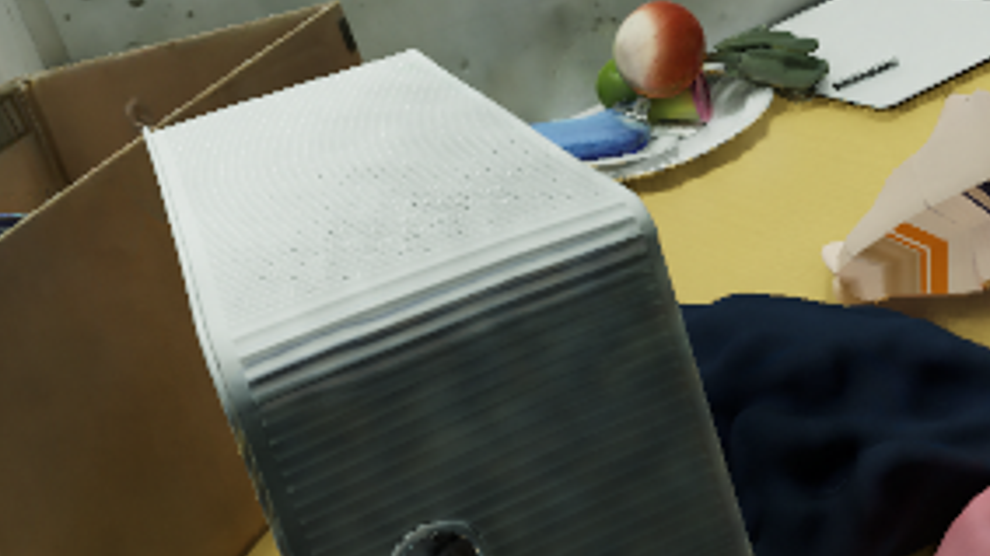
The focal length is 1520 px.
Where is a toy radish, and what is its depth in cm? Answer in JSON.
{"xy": [655, 61], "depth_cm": 130.9}
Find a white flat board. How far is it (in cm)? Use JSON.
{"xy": [904, 33], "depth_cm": 136.1}
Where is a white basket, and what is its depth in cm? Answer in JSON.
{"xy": [463, 281], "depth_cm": 51.9}
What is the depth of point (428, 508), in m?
0.528
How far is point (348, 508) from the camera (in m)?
0.523
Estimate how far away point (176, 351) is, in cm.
93.6
